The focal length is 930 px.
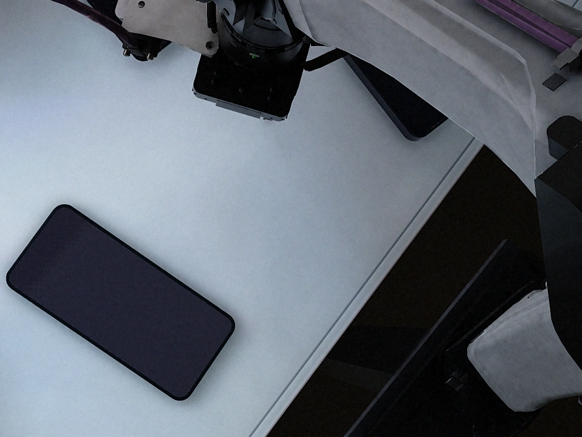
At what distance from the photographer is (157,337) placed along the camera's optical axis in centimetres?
70.6

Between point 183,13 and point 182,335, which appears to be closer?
point 183,13

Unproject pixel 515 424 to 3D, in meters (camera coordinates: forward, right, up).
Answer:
(0.583, 0.141, -0.129)

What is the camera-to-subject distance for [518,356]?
511mm

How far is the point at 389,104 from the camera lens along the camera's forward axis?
74.0 cm

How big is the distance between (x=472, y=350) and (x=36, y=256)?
1.102 ft

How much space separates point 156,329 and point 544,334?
0.340 meters

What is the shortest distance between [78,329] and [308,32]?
0.356 metres

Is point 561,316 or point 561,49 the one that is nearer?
point 561,49

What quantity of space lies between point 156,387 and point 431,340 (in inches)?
8.69

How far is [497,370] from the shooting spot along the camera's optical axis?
0.547m

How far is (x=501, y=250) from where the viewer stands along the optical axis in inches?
29.88

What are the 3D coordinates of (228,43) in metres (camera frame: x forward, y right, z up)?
(0.578, -0.039, 0.109)

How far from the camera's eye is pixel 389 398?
733mm

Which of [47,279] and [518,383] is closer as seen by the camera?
[518,383]

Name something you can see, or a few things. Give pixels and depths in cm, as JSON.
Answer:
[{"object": "phone", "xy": [169, 341], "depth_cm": 70.7}]

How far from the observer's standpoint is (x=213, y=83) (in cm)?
60.1

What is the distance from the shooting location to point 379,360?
939 millimetres
